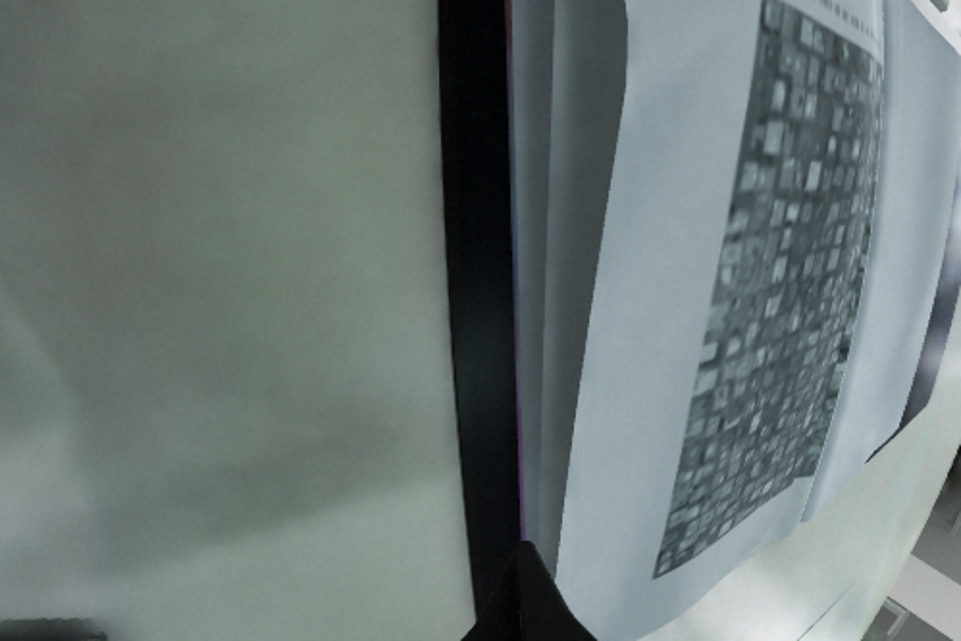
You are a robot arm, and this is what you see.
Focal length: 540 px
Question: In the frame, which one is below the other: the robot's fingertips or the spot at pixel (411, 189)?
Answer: The robot's fingertips.

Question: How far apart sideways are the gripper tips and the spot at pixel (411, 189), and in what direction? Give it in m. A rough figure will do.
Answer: Left: 0.02 m.

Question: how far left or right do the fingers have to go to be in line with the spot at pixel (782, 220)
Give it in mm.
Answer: Right: 75 mm.

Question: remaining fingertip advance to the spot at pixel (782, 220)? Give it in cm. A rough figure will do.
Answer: About 6 cm.

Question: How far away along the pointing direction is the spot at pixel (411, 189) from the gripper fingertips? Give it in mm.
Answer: About 24 mm.

